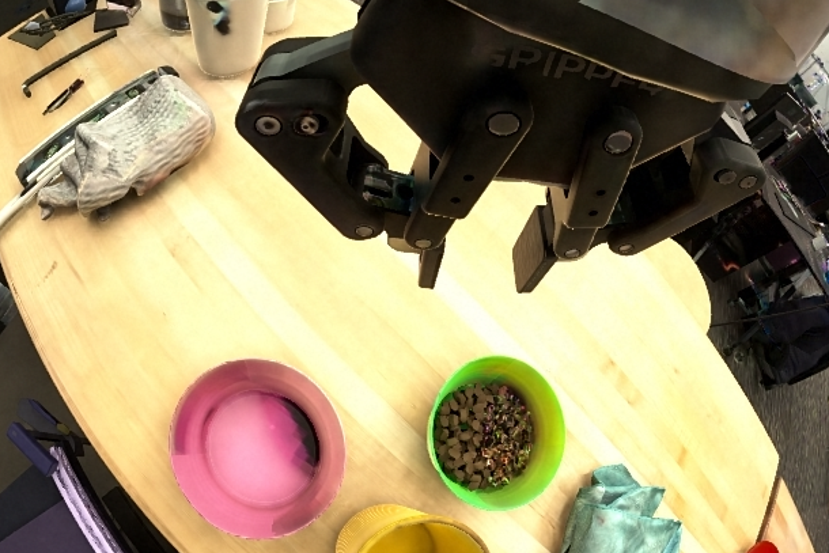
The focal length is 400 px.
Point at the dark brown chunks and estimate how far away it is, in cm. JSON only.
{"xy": [483, 415], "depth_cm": 31.7}
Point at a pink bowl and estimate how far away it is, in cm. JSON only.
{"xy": [234, 443], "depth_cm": 26.6}
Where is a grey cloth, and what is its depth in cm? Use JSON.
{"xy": [102, 175], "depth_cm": 24.4}
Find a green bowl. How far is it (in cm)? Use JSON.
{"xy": [534, 386], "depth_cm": 32.1}
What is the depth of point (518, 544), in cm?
30.9
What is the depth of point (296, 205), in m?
0.35
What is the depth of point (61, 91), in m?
0.30
